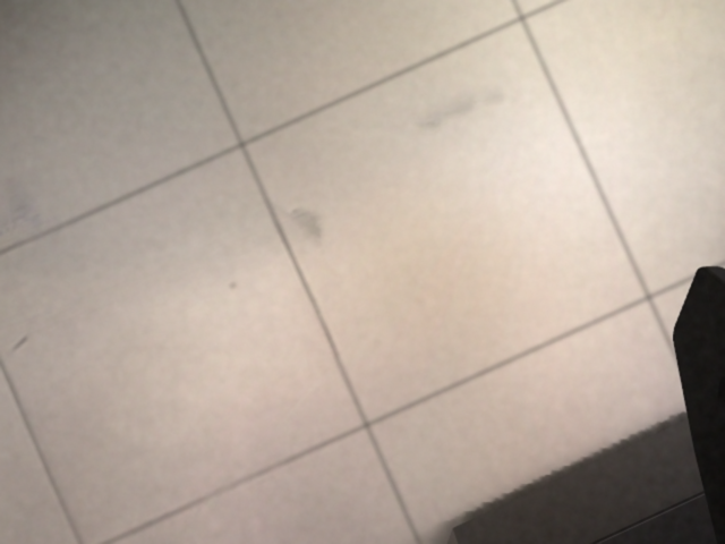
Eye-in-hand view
The image puts pixel column 214, row 427 at a depth of 1.00 metres.
Measured point to point, pixel column 531, row 528 and pixel column 169, row 127 are 0.66 metres apart.
Pixel column 454, row 24 has a depth from the camera of 1.00 metres.
Relative to the camera, pixel column 163, row 253 sits at a depth of 1.00 metres.
In camera coordinates, pixel column 147, row 398 has a depth of 1.00 metres.
Of pixel column 5, row 27 and pixel column 531, row 528, the one with the larger depth is pixel column 5, row 27.
The distance between the lens and pixel column 169, row 127 is 1.00 metres.
